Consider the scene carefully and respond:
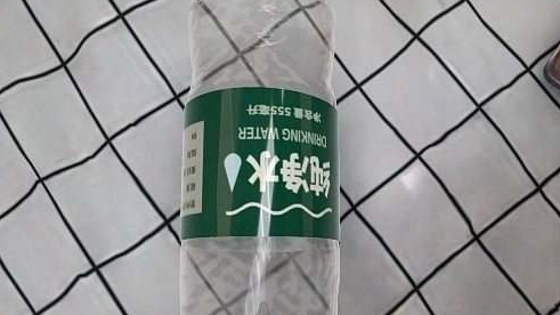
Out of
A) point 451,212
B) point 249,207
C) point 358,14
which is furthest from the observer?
point 358,14

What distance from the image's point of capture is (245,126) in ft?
0.692

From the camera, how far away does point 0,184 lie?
10.95 inches

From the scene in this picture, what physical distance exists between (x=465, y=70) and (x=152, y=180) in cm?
15.6

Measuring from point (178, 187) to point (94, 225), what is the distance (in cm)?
4.1

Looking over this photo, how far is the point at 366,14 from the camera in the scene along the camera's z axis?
0.966 ft

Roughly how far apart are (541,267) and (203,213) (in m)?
0.155

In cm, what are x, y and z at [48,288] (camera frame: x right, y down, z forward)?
(-10.4, 5.9, 26.5)

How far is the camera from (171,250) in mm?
268

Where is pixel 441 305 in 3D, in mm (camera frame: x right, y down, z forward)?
(73, 67, 253)

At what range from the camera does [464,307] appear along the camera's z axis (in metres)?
0.254

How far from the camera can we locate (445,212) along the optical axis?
25.7 cm

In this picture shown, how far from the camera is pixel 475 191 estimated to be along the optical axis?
0.848 ft

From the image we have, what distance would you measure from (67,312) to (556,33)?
0.877 feet

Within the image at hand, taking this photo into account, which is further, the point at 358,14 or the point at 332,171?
the point at 358,14

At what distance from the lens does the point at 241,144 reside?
0.688ft

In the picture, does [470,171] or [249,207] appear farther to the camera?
[470,171]
